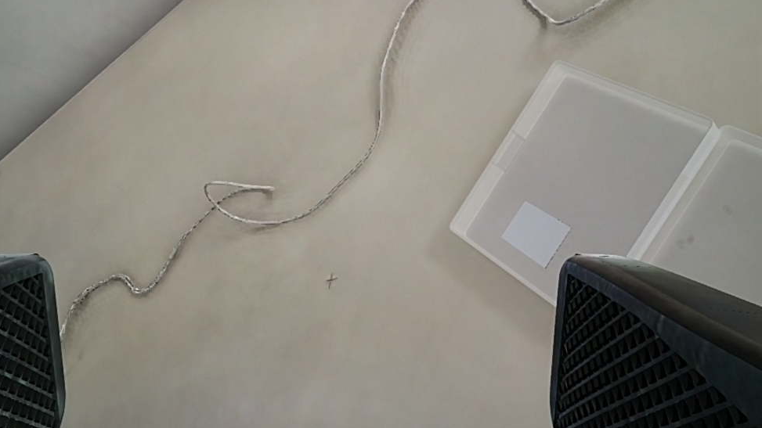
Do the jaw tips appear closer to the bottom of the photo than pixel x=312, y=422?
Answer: No.
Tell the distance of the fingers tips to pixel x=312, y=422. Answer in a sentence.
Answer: That's about 346 millimeters.
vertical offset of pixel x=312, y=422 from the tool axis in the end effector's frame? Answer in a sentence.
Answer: Move 207 millimeters down.
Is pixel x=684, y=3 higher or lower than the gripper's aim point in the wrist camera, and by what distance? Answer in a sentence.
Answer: You need 34 millimeters up.
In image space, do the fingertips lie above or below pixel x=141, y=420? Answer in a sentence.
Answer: The fingertips appear above pixel x=141, y=420 in the frame.
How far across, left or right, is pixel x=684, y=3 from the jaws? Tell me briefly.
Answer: About 170 millimeters right, I think.
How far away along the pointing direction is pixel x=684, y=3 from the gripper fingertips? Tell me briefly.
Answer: 274 millimeters along the approach axis.
